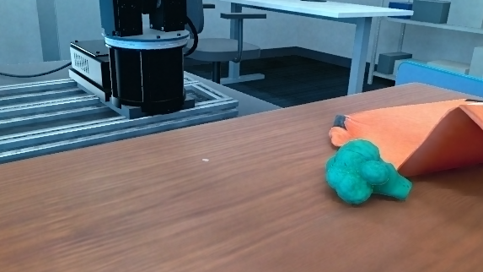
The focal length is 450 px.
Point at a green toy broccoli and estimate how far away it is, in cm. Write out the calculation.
Position in the image: (349, 177)
Edges: (344, 200), (385, 161)
Size in pixels = √((385 - 344)² + (200 - 161)²) = 57 px
True size ≈ 3.8 cm
Depth = focal length × true size / size in pixels = 450 × 3.8 / 57 = 30.0 cm
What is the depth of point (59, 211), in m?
0.261
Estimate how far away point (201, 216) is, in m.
0.264
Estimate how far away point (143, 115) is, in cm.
51.3
